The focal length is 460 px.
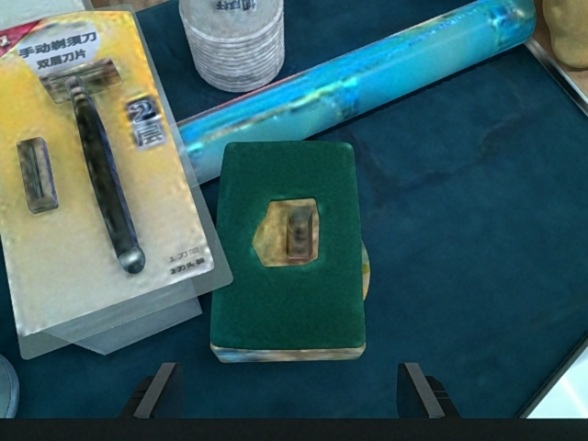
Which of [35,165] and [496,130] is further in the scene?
[496,130]

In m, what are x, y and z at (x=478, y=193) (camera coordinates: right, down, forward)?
(0.131, -0.019, 0.330)

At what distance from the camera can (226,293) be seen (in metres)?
0.220

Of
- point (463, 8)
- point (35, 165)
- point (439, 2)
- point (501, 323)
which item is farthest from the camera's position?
point (439, 2)

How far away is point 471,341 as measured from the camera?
0.944 ft

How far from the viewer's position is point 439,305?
11.69 inches

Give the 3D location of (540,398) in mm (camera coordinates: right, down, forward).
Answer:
(143, 103, 269)

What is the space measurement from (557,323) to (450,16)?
0.227m

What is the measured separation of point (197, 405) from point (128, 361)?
2.00 inches

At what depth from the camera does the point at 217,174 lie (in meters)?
0.313

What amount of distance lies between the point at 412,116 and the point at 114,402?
0.284 metres

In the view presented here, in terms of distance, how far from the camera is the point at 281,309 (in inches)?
8.56

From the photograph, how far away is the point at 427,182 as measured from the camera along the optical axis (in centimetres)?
33.3

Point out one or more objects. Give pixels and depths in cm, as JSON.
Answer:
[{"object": "yellow razor package", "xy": [81, 166], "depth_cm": 24.3}, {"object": "stacked paper cups", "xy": [269, 31], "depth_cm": 32.3}]

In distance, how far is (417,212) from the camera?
1.061 ft

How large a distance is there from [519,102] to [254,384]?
0.947ft

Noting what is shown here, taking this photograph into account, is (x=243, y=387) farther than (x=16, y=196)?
Yes

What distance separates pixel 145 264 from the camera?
0.728 feet
